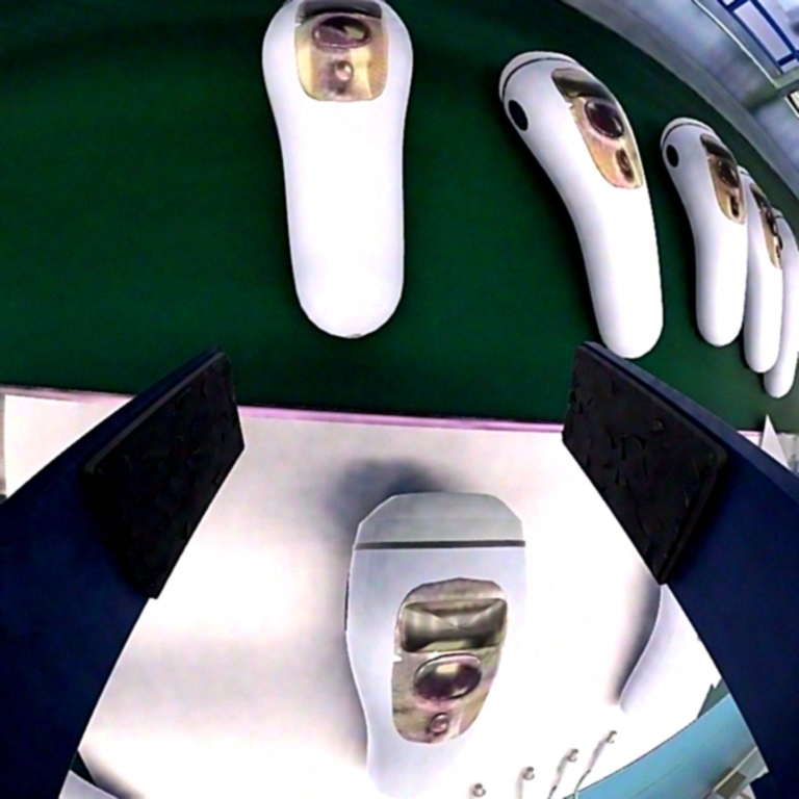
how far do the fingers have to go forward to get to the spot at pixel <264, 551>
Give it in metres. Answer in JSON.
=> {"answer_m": 0.031}
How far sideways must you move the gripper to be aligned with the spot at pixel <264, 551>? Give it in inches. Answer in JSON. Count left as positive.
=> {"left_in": 2.2}
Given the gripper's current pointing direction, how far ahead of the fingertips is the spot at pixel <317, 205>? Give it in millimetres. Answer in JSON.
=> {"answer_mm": 62}
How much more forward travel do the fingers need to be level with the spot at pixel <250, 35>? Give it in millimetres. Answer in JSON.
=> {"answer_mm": 143}
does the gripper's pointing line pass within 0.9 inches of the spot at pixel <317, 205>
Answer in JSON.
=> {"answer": false}
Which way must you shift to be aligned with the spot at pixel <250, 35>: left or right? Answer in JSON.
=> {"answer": "left"}
